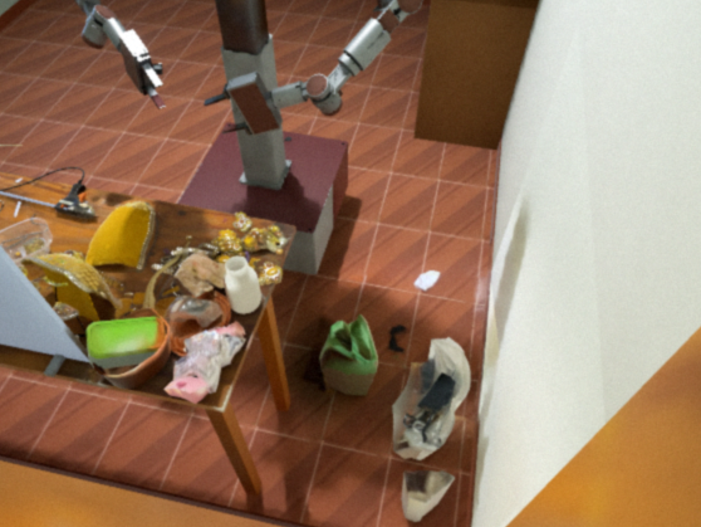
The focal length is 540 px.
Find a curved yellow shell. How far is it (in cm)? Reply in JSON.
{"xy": [127, 219], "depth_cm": 133.9}
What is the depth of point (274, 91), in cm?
139.5
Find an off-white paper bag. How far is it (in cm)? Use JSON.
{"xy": [429, 491], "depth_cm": 157.0}
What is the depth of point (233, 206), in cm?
216.1
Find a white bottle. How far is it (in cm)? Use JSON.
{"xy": [241, 298], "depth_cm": 119.7}
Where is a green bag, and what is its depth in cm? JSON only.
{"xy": [354, 347], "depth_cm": 184.4}
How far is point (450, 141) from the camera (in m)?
2.90
